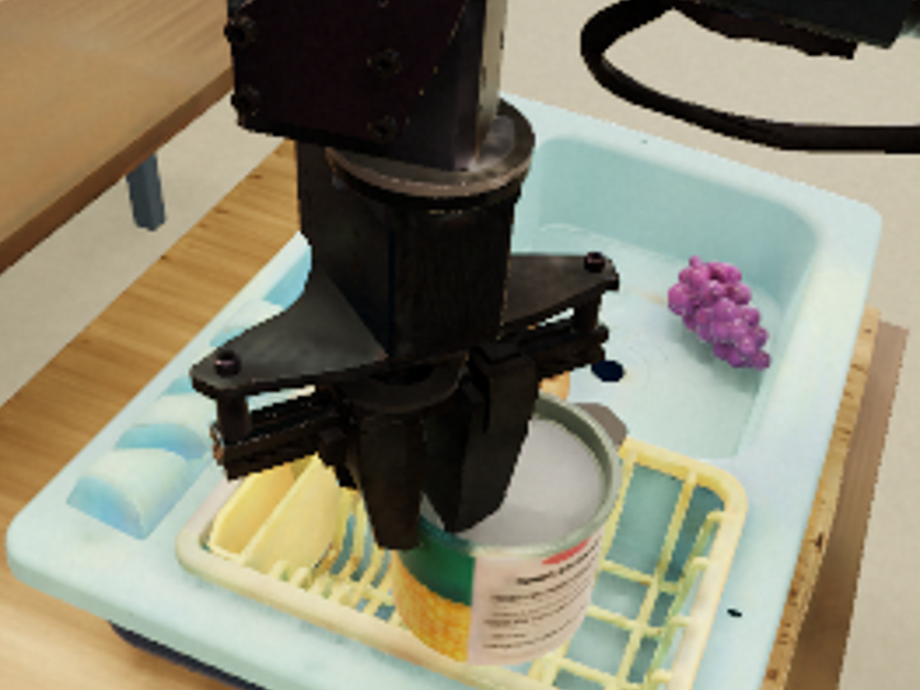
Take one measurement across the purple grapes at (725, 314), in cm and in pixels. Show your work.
True span ≈ 3.4 cm
Endpoints: (701, 339), (749, 291)
Apparent span = √((749 - 701)² + (339 - 291)²) = 68 px
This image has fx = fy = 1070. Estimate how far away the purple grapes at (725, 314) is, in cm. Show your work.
Distance from the camera = focal length · true span / apparent span = 1070 · 3.4 / 68 = 53.5 cm
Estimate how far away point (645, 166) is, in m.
0.590
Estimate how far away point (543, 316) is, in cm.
24.5
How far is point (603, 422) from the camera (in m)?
0.307
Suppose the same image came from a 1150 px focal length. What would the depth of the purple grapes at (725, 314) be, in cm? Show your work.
Distance from the camera = focal length · true span / apparent span = 1150 · 3.4 / 68 = 57.5 cm
